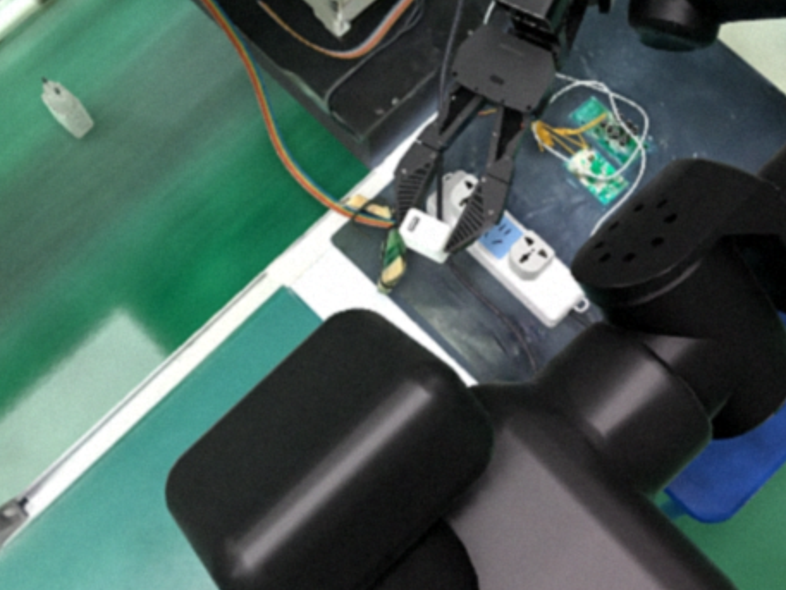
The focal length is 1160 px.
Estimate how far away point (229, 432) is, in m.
0.571
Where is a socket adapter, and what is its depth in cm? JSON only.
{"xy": [527, 248], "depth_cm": 110.6}
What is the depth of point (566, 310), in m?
1.126
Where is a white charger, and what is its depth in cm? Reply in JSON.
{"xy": [425, 227], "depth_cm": 96.9}
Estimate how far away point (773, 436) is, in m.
1.410
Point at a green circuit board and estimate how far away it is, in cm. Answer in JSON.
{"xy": [609, 135], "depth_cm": 119.2}
